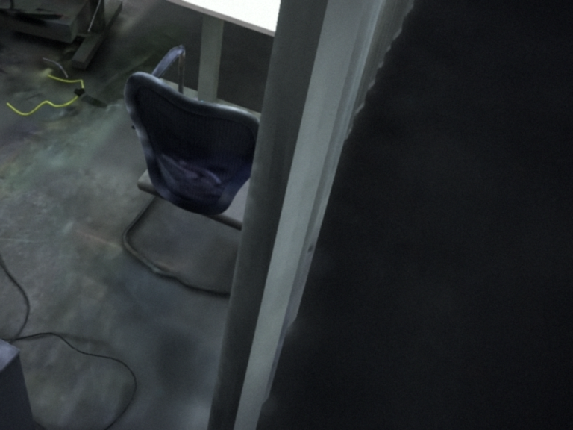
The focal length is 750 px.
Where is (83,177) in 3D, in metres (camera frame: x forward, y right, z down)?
(3.394, -0.914, -0.170)

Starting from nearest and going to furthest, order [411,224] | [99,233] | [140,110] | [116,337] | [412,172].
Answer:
[140,110], [116,337], [99,233], [411,224], [412,172]

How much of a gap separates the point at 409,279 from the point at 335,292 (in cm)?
34.7

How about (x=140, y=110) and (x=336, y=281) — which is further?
(x=336, y=281)

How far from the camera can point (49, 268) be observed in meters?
3.04

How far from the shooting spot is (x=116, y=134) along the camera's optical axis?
3.61 m

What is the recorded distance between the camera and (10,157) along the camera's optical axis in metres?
3.41

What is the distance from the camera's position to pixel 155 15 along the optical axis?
431.4cm

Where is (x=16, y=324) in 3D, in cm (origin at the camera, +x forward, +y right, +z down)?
(284.2, -101.9, 41.3)

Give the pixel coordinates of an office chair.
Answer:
(176, 134)

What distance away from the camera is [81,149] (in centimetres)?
350.8

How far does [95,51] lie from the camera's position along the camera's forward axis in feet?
13.16

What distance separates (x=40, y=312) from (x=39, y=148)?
0.92 m

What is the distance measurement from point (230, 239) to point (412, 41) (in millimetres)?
1963

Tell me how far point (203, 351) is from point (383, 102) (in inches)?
72.72

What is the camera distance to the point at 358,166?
3703mm

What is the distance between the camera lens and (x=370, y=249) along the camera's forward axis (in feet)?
10.99

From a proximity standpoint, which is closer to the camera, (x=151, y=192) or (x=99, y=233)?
(x=151, y=192)
